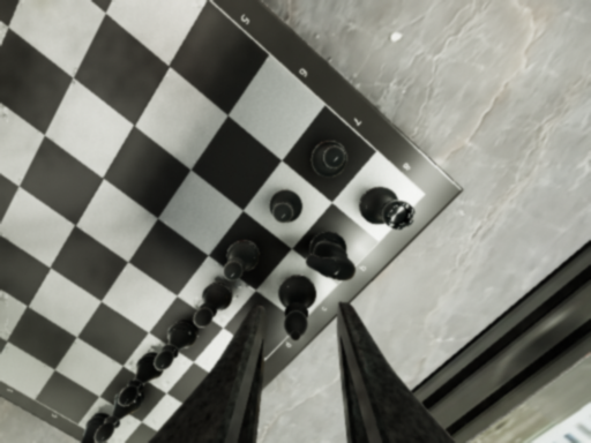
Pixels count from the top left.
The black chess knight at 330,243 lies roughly 3 centimeters from the fingertips.
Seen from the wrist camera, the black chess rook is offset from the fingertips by 3 centimeters right.
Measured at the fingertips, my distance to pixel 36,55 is 17 centimeters.
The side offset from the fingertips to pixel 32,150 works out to 13 centimeters left.
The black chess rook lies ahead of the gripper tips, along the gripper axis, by 1 centimeter.
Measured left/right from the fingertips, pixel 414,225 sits 6 centimeters right.
